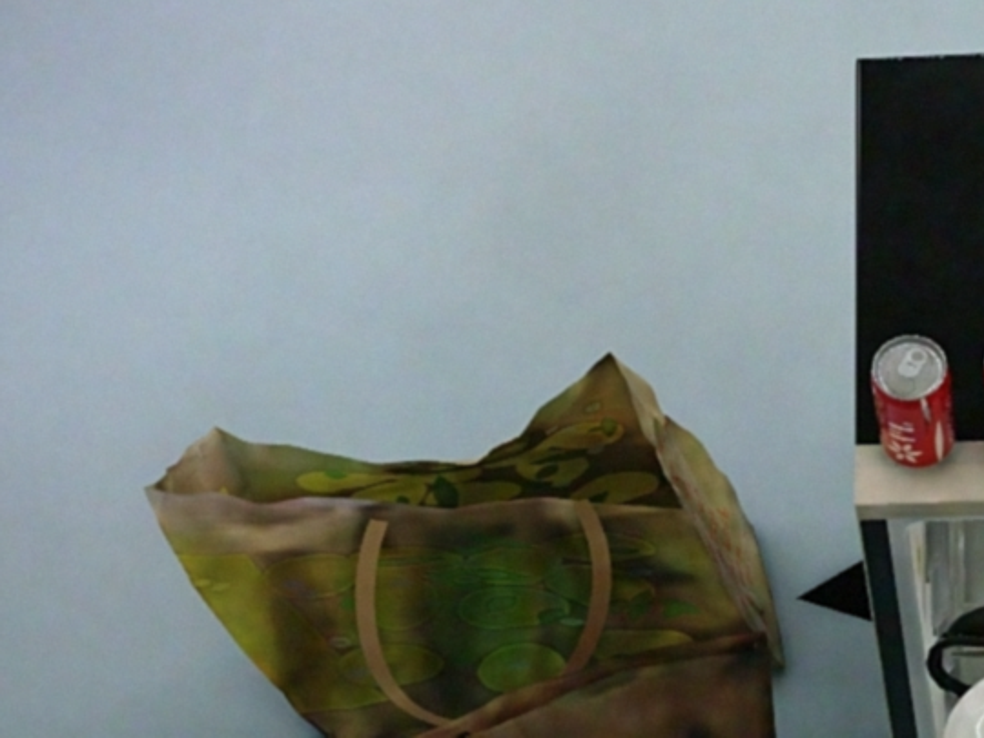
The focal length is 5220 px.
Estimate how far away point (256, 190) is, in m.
4.944
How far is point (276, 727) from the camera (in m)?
4.635
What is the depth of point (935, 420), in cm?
371.3
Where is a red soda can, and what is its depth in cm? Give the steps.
Position in the image: (901, 385)
Opposite edges: (874, 407), (952, 396)
Apparent size = sqrt((952 - 874)^2 + (407 - 396)^2) = 79 px
Physical size ≈ 5.7 cm
Depth = focal length * physical size / apparent size = 5220 * 5.7 / 79 = 376.6 cm
